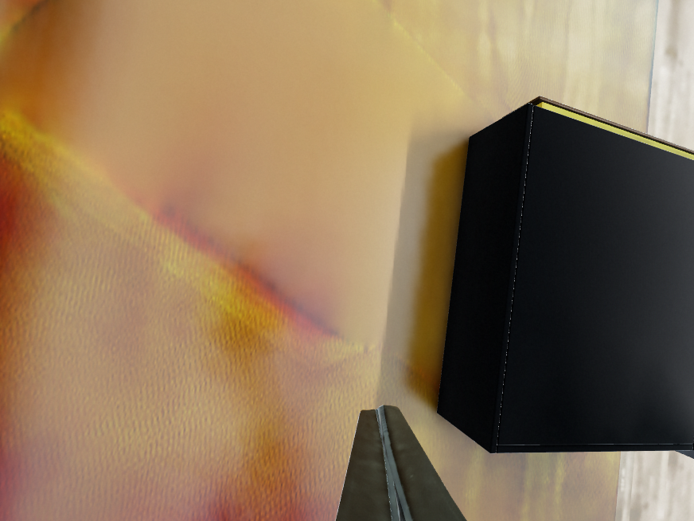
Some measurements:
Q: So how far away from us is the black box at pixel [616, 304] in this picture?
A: about 10.4 inches
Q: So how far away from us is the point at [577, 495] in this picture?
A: about 13.3 inches
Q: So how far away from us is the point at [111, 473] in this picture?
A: about 8.8 inches
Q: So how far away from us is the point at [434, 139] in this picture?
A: about 11.7 inches
